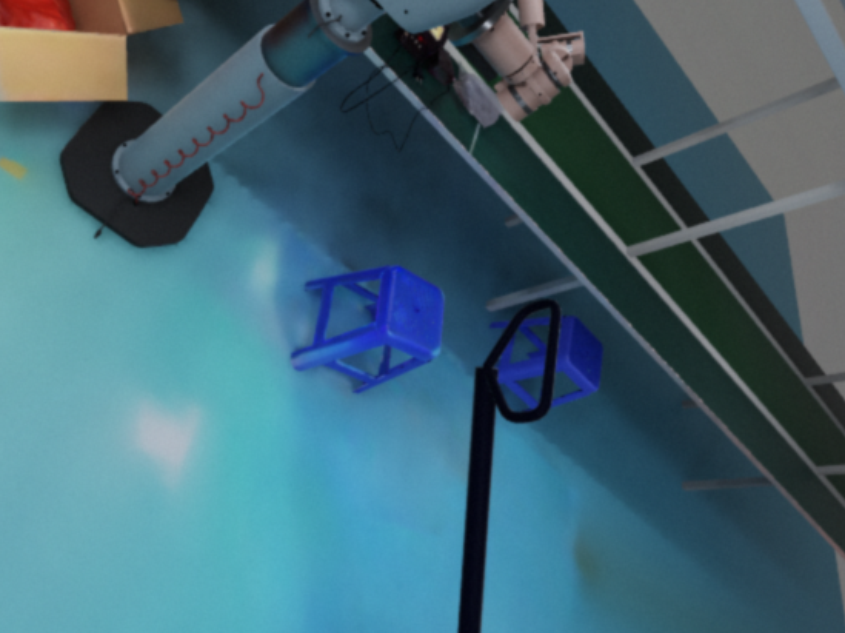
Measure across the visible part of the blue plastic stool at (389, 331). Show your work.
Real span ≈ 44.6 cm
Endpoints: (317, 318), (441, 341)
Span in pixels = √((441 − 317)² + (341 − 318)²) = 126 px
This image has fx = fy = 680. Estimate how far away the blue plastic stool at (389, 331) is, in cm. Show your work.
Depth = focal length × real span / span in pixels = 680 × 44.6 / 126 = 240.7 cm
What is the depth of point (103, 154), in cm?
207.5
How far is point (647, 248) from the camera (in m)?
2.729
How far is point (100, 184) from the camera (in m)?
2.039
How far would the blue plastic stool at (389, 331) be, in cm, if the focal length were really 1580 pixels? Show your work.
Depth = focal length × real span / span in pixels = 1580 × 44.6 / 126 = 559.3 cm
